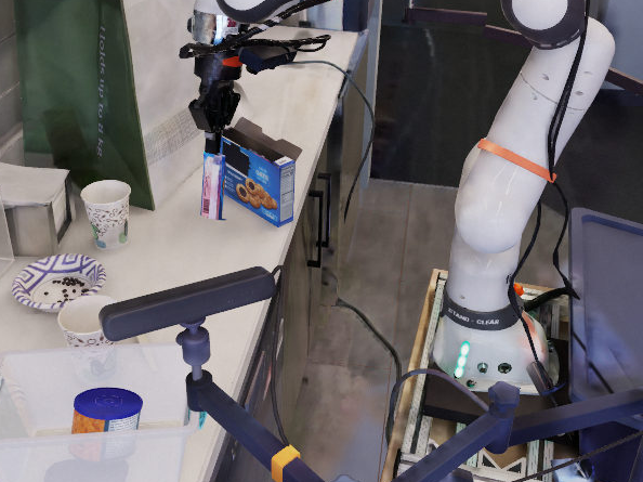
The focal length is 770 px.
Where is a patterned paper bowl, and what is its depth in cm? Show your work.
Location: (40, 272)
Opposite edges: (18, 300), (98, 261)
Apparent size = √((98 − 18)² + (300 − 261)²) = 89 px
True size ≈ 14.7 cm
Distance from the camera = focal length × true size / apparent size = 770 × 14.7 / 89 = 127.2 cm
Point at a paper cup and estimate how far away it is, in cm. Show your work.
Location: (96, 196)
Opposite edges: (105, 179), (105, 251)
Apparent size = 251 − 179 = 72 px
True size ≈ 13.5 cm
Distance from the camera = focal length × true size / apparent size = 770 × 13.5 / 72 = 144.4 cm
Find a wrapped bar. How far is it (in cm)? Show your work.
Location: (213, 197)
Opposite edges: (213, 153), (213, 218)
Apparent size = 218 − 153 = 65 px
True size ≈ 11.0 cm
Distance from the camera = focal length × true size / apparent size = 770 × 11.0 / 65 = 130.3 cm
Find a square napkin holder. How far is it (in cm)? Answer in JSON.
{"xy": [26, 241], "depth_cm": 141.8}
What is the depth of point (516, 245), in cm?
124.4
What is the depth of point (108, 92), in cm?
154.4
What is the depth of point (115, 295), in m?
1.35
